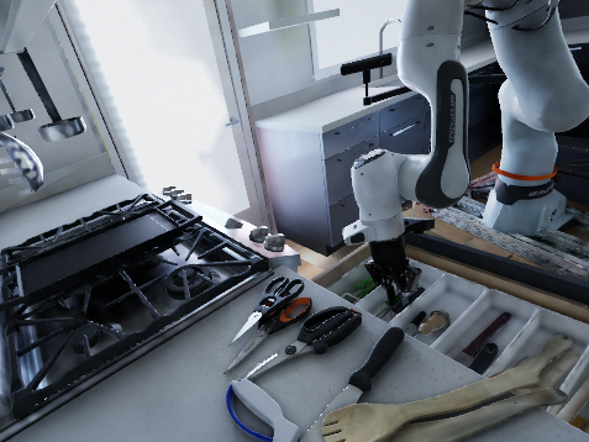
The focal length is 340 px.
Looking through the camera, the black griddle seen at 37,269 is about 81.1 cm away.
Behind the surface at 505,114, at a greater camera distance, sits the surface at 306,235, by 155.3 cm.
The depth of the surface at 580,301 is 70.6 cm.
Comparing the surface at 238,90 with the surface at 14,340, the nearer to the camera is the surface at 14,340.
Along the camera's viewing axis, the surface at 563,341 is 70.1 cm out.
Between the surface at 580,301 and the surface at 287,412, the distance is 61.4 cm.
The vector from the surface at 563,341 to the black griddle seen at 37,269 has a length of 118.8 cm.
